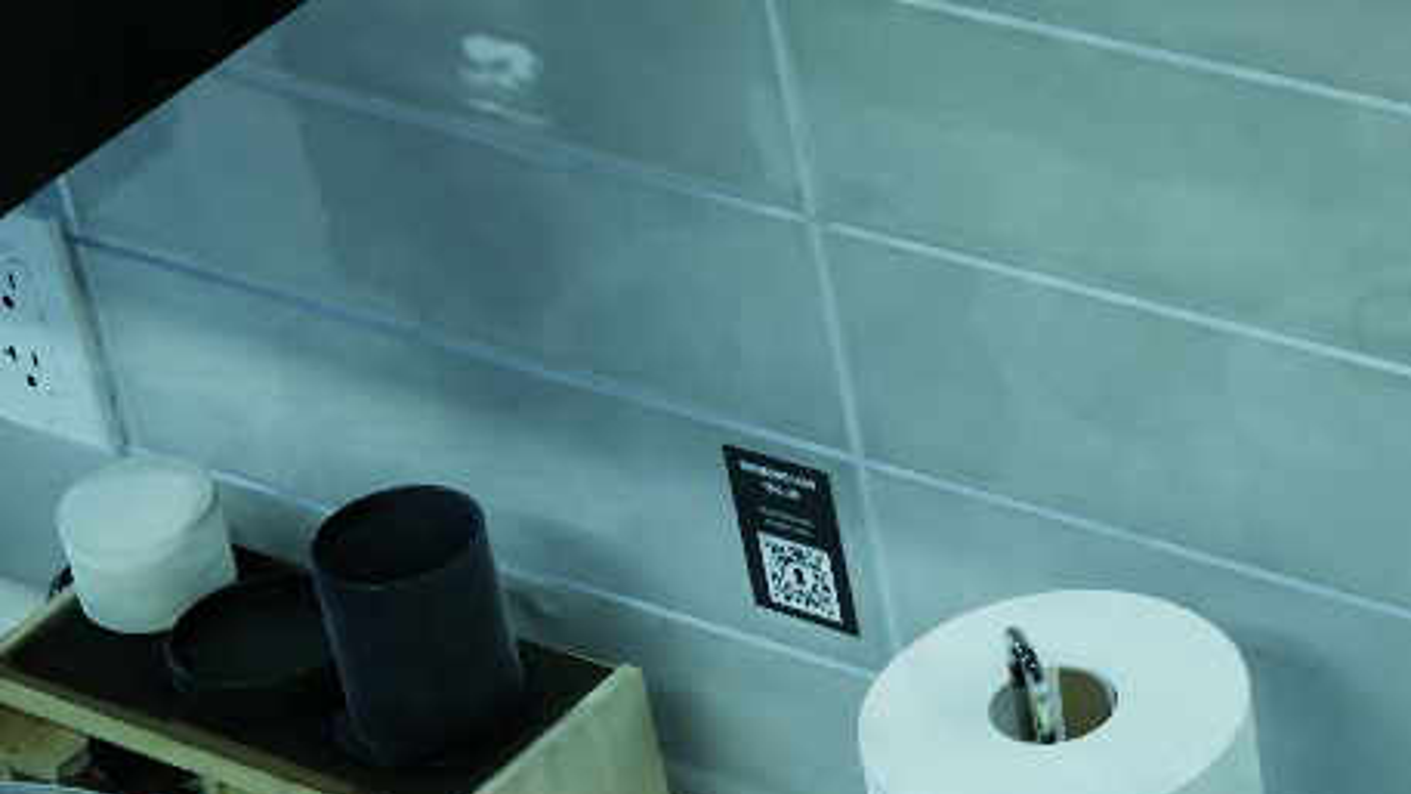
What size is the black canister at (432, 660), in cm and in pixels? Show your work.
Real size: about 11.0 cm
Edges: (404, 485), (449, 765)
Size in pixels = sqrt((449 - 404)^2 + (765 - 485)^2) = 284 px
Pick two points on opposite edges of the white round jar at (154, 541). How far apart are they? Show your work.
Real size: about 6.2 cm
Edges: (71, 562), (225, 524)
Size in pixels = sqrt((225 - 71)^2 + (562 - 524)^2) = 159 px
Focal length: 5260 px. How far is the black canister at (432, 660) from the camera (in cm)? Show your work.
Depth = focal length * real size / size in pixels = 5260 * 11.0 / 284 = 203.7 cm
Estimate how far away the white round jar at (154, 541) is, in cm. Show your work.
Depth = focal length * real size / size in pixels = 5260 * 6.2 / 159 = 205.1 cm
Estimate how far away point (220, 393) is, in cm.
215.2
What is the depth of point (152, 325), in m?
2.152
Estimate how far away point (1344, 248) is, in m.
1.739
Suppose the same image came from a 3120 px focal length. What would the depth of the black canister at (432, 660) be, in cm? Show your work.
Depth = focal length * real size / size in pixels = 3120 * 11.0 / 284 = 120.8 cm
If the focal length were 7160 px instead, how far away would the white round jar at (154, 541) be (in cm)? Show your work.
Depth = focal length * real size / size in pixels = 7160 * 6.2 / 159 = 279.2 cm
